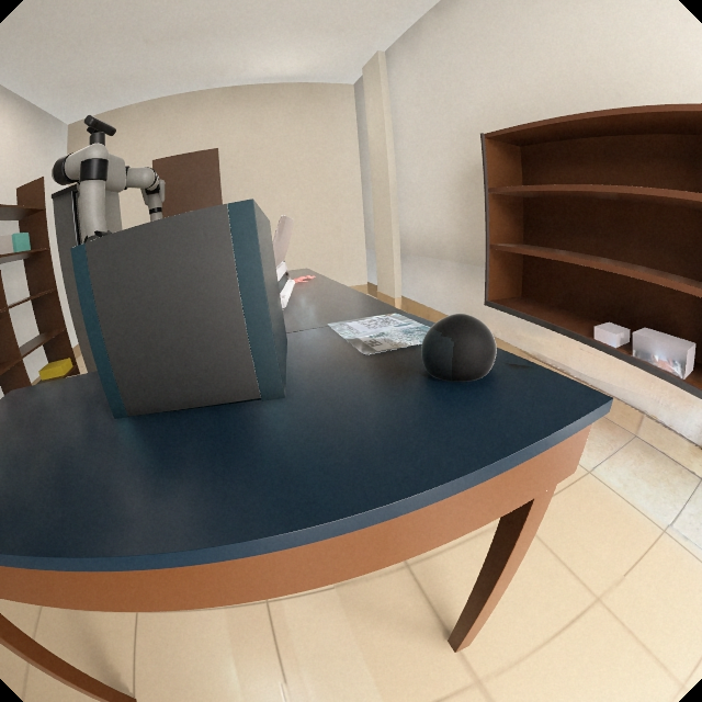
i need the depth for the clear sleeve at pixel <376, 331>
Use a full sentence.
The distance from the camera to the clear sleeve at pixel <376, 331> is 58.1 cm.

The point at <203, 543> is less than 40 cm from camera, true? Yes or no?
Yes.

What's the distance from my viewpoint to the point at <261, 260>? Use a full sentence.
From the lens, the point at <261, 260> is about 32.8 cm away.

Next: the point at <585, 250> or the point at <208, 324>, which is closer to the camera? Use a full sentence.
Checking the point at <585, 250> against the point at <208, 324>, the one with less depth is the point at <208, 324>.

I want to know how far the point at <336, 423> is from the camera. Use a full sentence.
In camera coordinates, the point at <336, 423> has a depth of 31.3 cm.

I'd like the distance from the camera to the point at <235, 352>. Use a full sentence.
The z-distance from the camera to the point at <235, 352> is 34.9 cm.

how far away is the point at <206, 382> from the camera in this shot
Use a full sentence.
Looking through the camera, the point at <206, 382> is about 35.3 cm away.

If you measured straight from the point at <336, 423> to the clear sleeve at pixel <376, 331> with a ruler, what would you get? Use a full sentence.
From the point at <336, 423> to the clear sleeve at pixel <376, 331> it is 29.4 cm.

